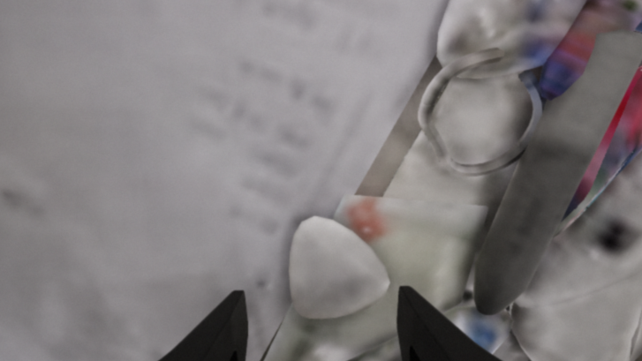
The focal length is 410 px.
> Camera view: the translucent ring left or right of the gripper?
Right.
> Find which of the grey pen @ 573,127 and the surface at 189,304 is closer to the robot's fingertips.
The surface at 189,304.
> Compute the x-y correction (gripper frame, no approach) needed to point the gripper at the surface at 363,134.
Right: 0.012 m / up: 0.042 m.
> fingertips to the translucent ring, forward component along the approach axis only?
~0.013 m.
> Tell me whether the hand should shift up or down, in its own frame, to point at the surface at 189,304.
Down.
